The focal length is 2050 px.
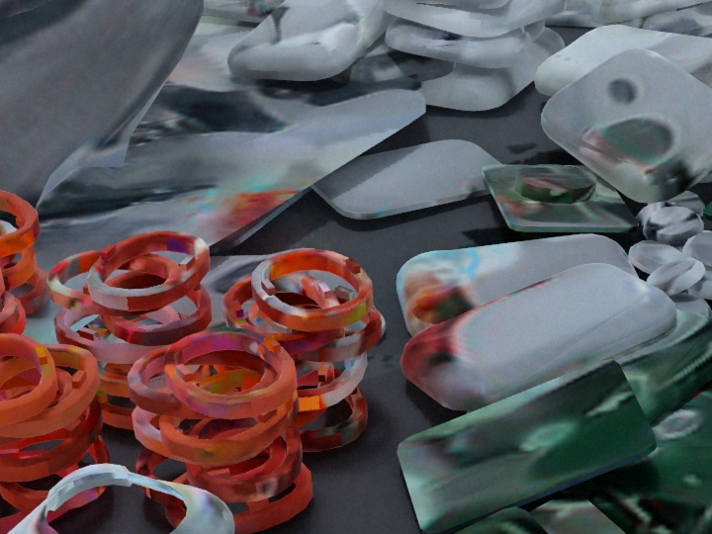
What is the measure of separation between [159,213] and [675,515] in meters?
0.164

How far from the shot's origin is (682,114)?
492mm

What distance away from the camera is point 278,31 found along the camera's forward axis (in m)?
0.557

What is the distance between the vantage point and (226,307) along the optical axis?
0.403 m

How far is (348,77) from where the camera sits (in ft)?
1.788

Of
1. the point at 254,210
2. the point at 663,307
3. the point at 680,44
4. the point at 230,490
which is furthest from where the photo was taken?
the point at 680,44

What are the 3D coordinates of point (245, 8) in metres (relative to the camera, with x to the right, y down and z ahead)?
(-0.032, -0.075, 0.597)

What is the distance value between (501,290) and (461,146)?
0.283 feet

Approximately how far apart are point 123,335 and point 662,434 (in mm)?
108

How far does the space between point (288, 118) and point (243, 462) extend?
150 mm

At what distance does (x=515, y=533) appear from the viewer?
1.173 feet

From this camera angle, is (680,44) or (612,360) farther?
(680,44)

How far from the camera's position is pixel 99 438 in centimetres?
39.6

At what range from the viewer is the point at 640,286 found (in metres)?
0.416

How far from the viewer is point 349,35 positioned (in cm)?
54.8

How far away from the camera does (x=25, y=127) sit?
0.463 m

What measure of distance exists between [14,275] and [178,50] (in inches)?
3.65

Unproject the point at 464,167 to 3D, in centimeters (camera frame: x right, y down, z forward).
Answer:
(2.7, -2.5, 51.0)

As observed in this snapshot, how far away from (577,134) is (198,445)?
0.170m

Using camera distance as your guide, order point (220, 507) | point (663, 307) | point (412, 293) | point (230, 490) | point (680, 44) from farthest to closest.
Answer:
point (680, 44), point (412, 293), point (663, 307), point (230, 490), point (220, 507)

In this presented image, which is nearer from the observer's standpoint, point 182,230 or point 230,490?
point 230,490

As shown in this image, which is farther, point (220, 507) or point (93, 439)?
point (93, 439)

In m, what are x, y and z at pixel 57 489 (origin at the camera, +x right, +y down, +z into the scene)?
(-0.051, 0.038, 0.349)
